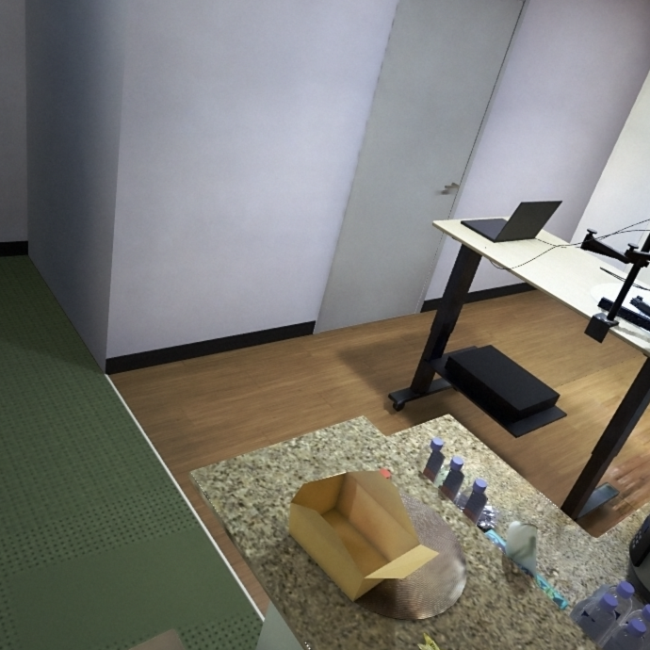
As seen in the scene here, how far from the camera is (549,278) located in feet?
8.551

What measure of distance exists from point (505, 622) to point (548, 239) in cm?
224.2

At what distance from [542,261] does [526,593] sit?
5.853ft

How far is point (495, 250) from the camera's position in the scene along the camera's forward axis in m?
2.759

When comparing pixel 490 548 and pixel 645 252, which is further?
pixel 645 252

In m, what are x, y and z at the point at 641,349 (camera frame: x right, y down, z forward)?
(1.146, 0.090, 2.218)

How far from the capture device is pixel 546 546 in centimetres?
161.9

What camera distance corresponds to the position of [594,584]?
60.83 inches

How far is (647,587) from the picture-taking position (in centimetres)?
151.4

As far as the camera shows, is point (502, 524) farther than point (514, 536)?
Yes

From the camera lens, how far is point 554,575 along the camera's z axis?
1.542m

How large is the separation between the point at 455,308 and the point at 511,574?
194.7 centimetres

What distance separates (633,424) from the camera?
8.312ft

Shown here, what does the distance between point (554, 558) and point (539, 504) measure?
0.189 meters

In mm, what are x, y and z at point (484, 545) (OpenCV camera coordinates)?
(365, 503, 1401)

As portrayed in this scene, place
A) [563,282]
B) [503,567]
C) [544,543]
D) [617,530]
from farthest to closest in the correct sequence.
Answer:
1. [563,282]
2. [617,530]
3. [544,543]
4. [503,567]

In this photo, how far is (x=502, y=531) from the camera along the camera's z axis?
163.0 cm
